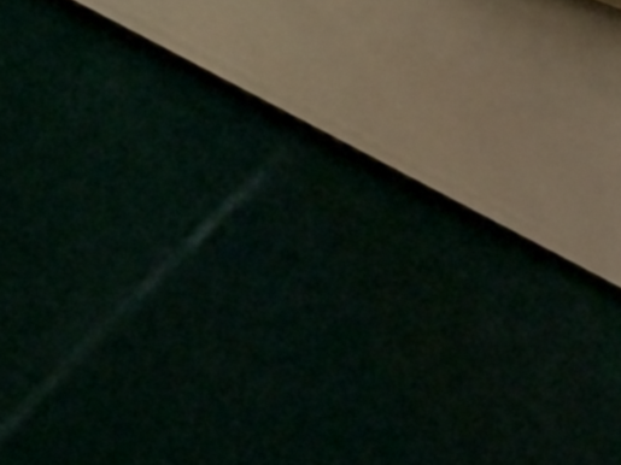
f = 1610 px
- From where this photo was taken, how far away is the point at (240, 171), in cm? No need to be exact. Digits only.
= 21
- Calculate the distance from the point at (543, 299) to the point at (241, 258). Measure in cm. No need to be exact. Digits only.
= 4
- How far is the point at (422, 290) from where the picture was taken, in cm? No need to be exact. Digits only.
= 21
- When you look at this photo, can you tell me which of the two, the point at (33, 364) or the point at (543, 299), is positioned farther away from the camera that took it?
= point at (543, 299)
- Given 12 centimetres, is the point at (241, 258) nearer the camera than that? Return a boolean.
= false
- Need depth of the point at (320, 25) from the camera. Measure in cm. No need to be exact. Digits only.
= 22
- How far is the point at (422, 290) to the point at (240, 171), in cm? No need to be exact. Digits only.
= 3
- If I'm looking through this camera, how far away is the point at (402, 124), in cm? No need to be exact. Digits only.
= 22
